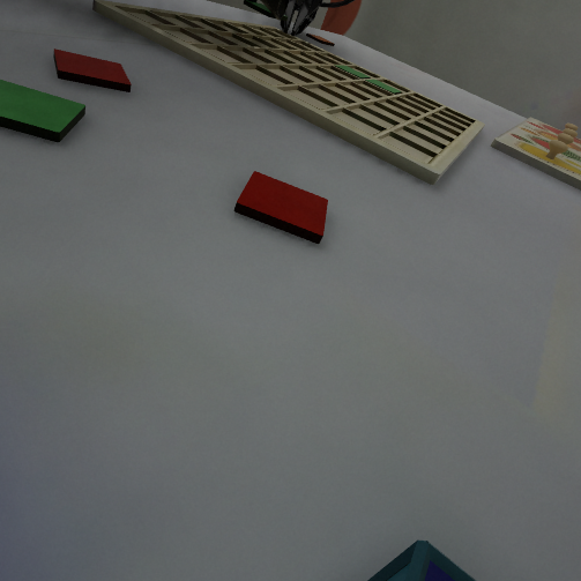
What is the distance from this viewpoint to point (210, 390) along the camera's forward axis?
6.8 centimetres

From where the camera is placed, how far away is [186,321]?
0.254 ft

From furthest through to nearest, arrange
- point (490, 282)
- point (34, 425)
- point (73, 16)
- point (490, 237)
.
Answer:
1. point (73, 16)
2. point (490, 237)
3. point (490, 282)
4. point (34, 425)

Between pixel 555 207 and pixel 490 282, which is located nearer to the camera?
pixel 490 282

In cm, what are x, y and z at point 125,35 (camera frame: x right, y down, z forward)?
(-8.8, -13.5, 21.9)

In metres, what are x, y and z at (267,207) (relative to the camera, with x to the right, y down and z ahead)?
(-0.007, -0.023, 0.116)

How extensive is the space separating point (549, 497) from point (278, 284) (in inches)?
2.43

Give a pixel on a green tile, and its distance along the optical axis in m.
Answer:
(42, 120), 0.109 m

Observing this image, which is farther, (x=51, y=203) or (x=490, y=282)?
(x=490, y=282)

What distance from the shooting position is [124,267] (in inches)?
3.24

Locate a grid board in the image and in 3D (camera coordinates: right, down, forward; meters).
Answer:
(304, 69), at (0.008, -0.150, 0.290)

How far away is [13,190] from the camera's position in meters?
0.088

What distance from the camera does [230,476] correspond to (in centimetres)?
5.9

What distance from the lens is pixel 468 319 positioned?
0.378 ft

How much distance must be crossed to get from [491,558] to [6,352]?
7.5cm

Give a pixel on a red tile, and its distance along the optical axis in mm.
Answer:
(285,210), 118 mm

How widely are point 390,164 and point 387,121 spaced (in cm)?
6.7

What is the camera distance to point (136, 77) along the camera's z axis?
172mm

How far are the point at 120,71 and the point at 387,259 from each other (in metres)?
0.126

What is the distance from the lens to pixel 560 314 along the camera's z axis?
13.8 centimetres
